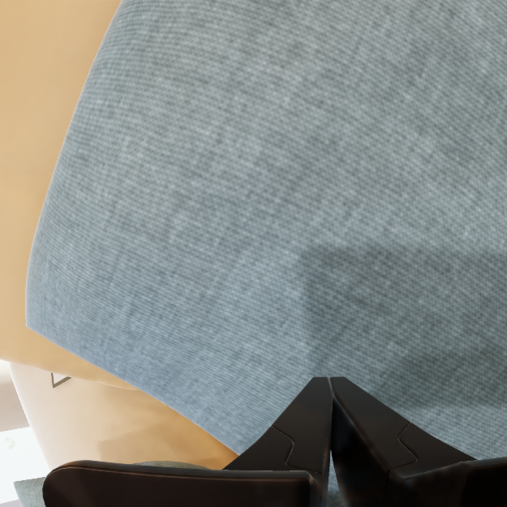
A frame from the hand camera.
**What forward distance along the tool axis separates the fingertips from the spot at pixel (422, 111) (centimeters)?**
Roughly 4 centimeters.

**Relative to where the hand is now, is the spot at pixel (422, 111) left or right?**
Right.

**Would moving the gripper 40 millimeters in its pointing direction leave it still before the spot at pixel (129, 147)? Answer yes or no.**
Yes.

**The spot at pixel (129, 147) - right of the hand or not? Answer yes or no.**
No.

